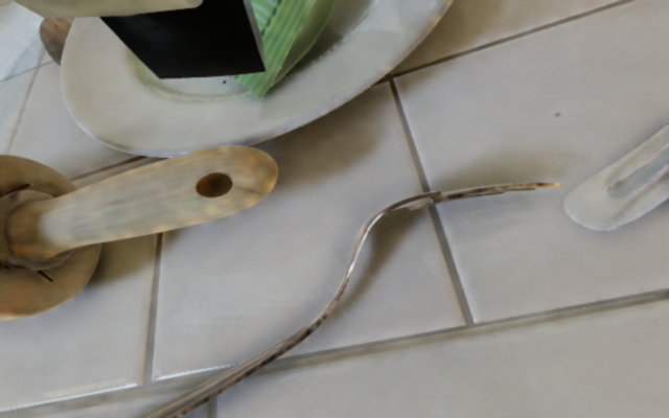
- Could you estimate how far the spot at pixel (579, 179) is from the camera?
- 0.103 m
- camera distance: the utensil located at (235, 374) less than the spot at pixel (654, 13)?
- yep
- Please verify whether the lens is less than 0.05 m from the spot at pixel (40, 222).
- nope
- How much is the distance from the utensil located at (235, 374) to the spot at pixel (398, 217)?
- 0.072 m
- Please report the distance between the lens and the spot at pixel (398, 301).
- 0.102 m
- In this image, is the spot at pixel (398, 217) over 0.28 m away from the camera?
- nope
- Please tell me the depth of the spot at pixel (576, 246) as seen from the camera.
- 0.096 m
